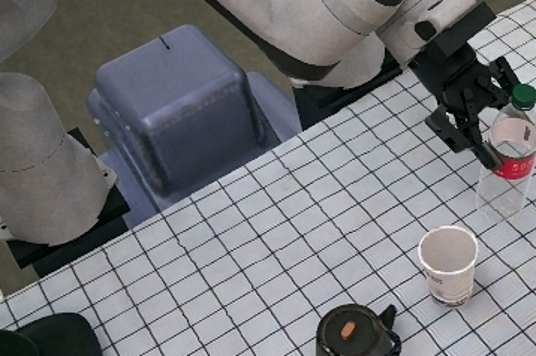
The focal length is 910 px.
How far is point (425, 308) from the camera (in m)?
1.153
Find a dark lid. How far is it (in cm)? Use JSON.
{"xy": [357, 337], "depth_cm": 107.4}
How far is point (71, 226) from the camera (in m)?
1.278
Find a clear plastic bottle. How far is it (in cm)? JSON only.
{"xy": [523, 133], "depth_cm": 105.2}
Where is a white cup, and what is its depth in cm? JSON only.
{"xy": [454, 264], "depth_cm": 116.8}
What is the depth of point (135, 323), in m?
1.190
